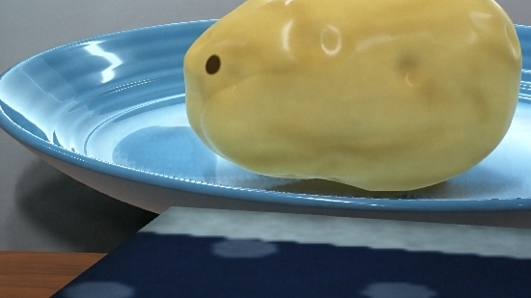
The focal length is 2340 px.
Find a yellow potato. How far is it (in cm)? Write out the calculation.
Position in the image: (312, 70)
Endpoints: (184, 78), (521, 78)
Size in the image = 521 - 184 = 337 px
True size: about 8.4 cm
Distance = focal length * true size / size in the image = 2340 * 8.4 / 337 = 58.3 cm
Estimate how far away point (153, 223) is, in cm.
31.4
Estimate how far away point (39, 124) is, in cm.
58.6
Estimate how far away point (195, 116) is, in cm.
57.7
